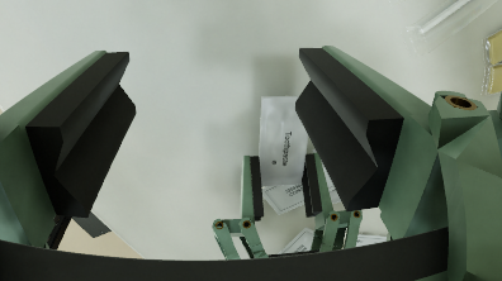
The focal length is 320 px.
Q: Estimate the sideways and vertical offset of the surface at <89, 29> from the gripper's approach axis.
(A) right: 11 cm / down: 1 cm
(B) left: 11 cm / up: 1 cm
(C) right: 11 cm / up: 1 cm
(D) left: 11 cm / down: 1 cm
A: (D)
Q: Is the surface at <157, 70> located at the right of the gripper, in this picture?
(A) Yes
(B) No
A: (B)
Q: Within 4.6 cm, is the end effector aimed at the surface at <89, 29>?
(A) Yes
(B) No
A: (B)
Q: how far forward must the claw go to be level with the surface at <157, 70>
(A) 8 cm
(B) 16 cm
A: (B)
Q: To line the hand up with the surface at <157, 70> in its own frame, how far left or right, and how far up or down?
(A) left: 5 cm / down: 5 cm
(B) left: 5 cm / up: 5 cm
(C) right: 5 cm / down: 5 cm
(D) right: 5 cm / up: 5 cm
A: (A)
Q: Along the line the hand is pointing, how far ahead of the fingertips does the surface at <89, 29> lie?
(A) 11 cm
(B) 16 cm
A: (B)
